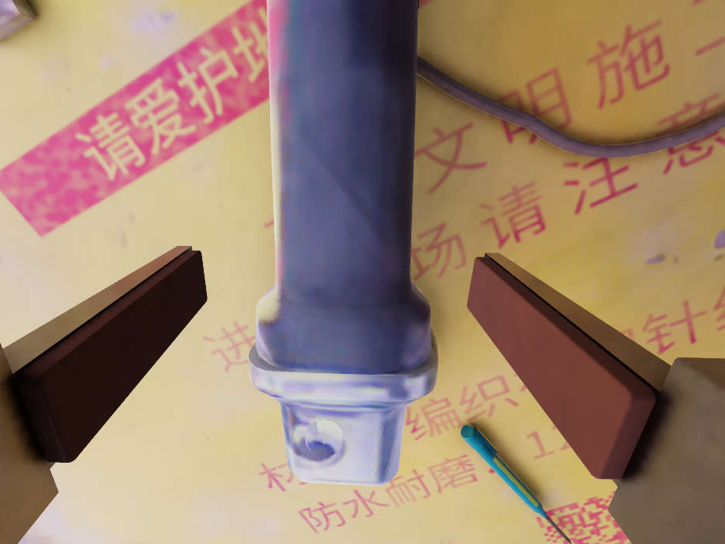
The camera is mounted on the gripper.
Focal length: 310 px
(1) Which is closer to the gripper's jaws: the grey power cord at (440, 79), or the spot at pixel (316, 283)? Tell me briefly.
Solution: I'd say the spot at pixel (316, 283).
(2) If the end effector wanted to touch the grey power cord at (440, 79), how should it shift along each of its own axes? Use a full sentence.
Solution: You'd move 5.0 centimeters to the right, 6.4 centimeters up and 9.6 centimeters forward.
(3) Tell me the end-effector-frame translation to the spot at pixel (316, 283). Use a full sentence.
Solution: You'd move 0.8 centimeters to the left, 1.3 centimeters down and 2.3 centimeters forward.
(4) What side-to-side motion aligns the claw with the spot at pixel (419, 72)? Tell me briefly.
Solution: Estimate: 3.9 centimeters to the right.
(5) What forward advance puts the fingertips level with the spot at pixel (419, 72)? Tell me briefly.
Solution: 9.7 centimeters ahead.
